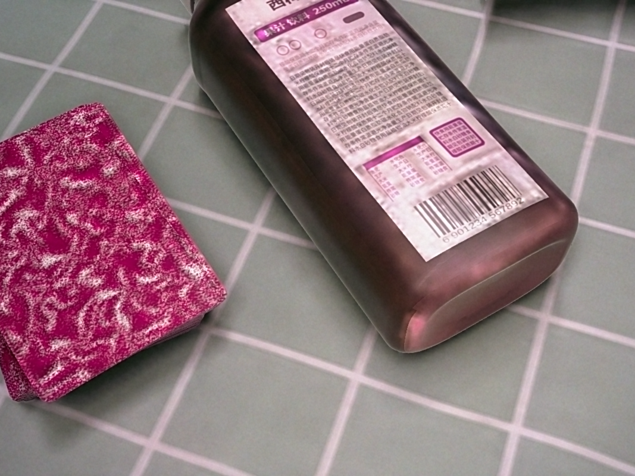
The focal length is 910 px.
Question: From this vantage point, how far off is point (437, 69), in m?
Answer: 0.278 meters.

Question: Depth estimate for point (609, 194), please. Give it in m.
Answer: 0.302 meters.

Question: Measure the dark brown bottle located at (387, 190) to point (609, 194), straight line. Give it in m.
Answer: 0.092 meters.

Question: So how far away from us is the dark brown bottle located at (387, 190) in this picture, in m?
Answer: 0.251 meters.

Question: Distance, point (34, 184) to point (437, 69), in m?
Answer: 0.129 meters.

Question: distance from camera to point (338, 43), in m?
Answer: 0.282 meters.

Question: What's the z-distance of point (34, 184) from the camera, in m?
Answer: 0.282 meters.

Question: How far from the camera would you say point (335, 66) is, in m?
Answer: 0.277 meters.

